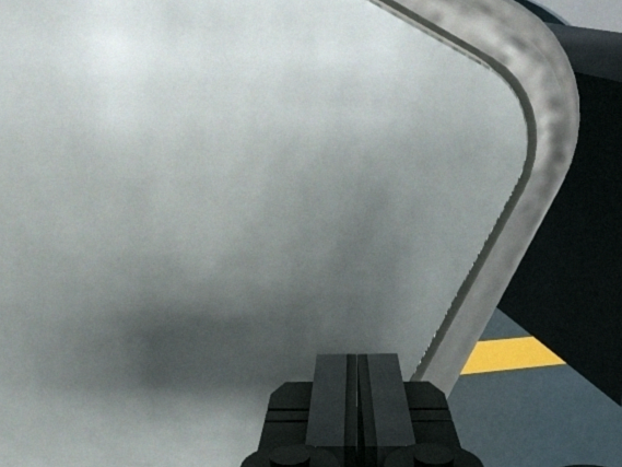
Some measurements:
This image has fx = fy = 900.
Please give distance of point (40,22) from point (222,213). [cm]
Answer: 4.4 cm
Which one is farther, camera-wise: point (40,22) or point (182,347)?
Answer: point (182,347)
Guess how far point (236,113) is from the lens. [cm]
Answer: 15.7 cm
